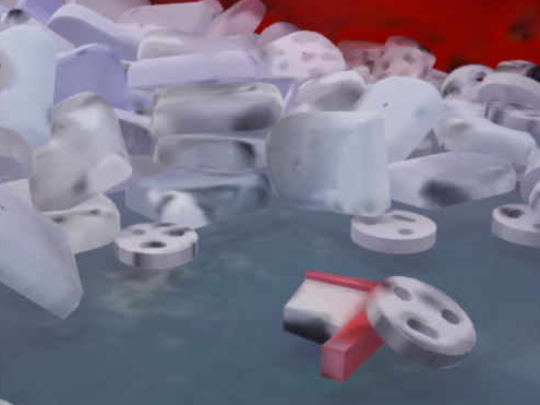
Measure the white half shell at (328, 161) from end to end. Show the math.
Real span ≈ 2.2 cm
Edges: (328, 111), (328, 211)
Span in the image = 211 − 111 = 100 px
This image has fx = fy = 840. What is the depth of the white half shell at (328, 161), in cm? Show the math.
Distance = focal length × real span ÷ span in the image = 840 × 2.2 ÷ 100 = 18.5 cm
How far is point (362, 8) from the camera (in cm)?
29.7
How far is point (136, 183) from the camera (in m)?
0.196
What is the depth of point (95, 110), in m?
0.186
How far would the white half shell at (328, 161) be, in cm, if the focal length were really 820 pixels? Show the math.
Distance = focal length × real span ÷ span in the image = 820 × 2.2 ÷ 100 = 18.0 cm
